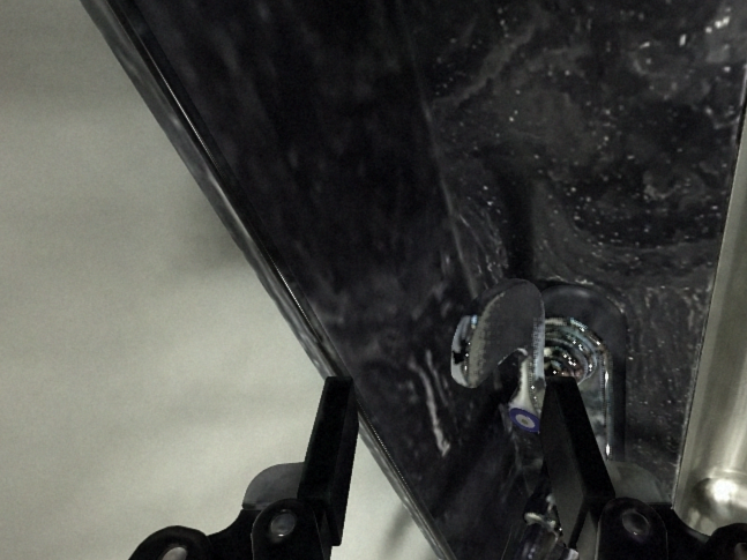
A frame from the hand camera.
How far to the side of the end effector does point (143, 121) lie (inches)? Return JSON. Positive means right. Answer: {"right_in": -3.3}
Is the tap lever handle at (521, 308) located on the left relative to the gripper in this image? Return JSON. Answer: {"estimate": false}
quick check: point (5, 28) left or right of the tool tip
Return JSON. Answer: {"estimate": "left"}
